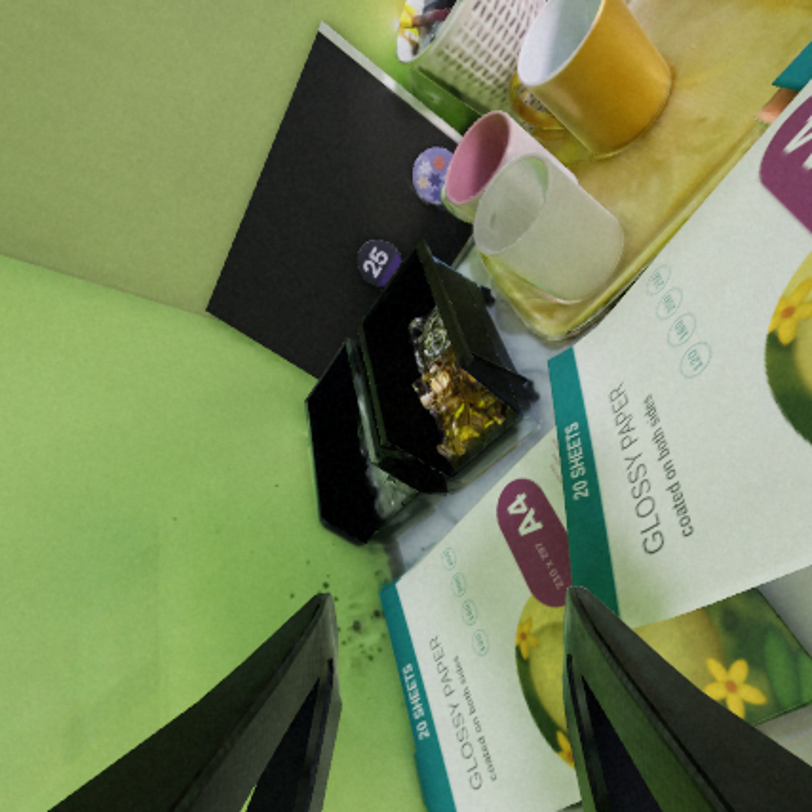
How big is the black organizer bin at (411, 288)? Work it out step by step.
Actual size ≈ 22.9 cm
Opposite edges: (387, 283), (484, 469)
Apparent size = sqrt((484 - 387)^2 + (469 - 283)^2) = 210 px
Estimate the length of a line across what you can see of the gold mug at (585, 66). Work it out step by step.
Actual size ≈ 12.8 cm
Opposite edges: (525, 38), (665, 103)
Apparent size = sqrt((665 - 525)^2 + (103 - 38)^2) = 154 px
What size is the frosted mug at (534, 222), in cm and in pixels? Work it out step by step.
Actual size ≈ 12.5 cm
Opposite edges: (489, 182), (602, 283)
Apparent size = sqrt((602 - 489)^2 + (283 - 182)^2) = 152 px
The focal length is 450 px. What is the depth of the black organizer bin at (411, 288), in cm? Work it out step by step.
Depth = focal length * actual size / apparent size = 450 * 22.9 / 210 = 49.1 cm
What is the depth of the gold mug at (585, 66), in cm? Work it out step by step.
Depth = focal length * actual size / apparent size = 450 * 12.8 / 154 = 37.4 cm
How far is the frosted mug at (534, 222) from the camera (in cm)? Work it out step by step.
Depth = focal length * actual size / apparent size = 450 * 12.5 / 152 = 37.0 cm
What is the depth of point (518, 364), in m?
0.450
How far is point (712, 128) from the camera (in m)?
0.343
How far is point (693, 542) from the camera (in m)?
0.209
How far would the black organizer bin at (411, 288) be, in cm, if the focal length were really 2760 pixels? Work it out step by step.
Depth = focal length * actual size / apparent size = 2760 * 22.9 / 210 = 301.0 cm
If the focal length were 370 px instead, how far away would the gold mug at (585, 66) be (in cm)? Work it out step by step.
Depth = focal length * actual size / apparent size = 370 * 12.8 / 154 = 30.8 cm
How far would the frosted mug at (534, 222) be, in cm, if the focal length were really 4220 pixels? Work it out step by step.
Depth = focal length * actual size / apparent size = 4220 * 12.5 / 152 = 347.0 cm
